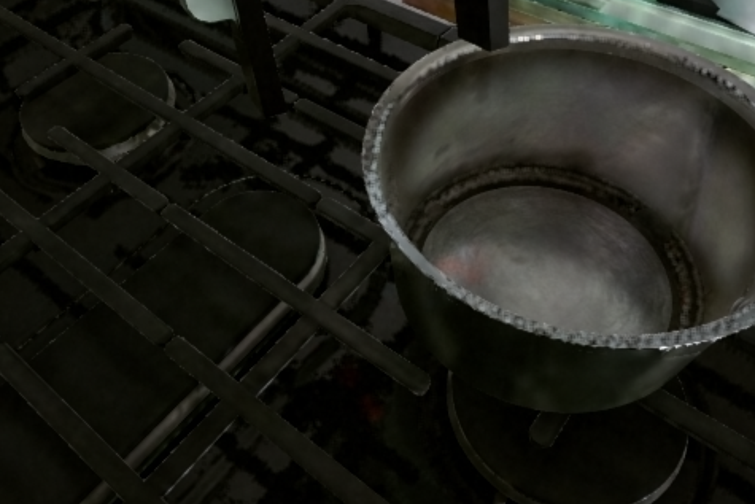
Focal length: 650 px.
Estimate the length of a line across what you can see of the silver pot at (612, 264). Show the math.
Actual size ~ 15.3 cm
Edges: (544, 23), (658, 387)
Apparent size = sqrt((658 - 544)**2 + (387 - 23)**2) = 381 px
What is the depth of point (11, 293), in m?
0.380
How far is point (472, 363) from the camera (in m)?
0.236
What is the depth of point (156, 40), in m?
0.528
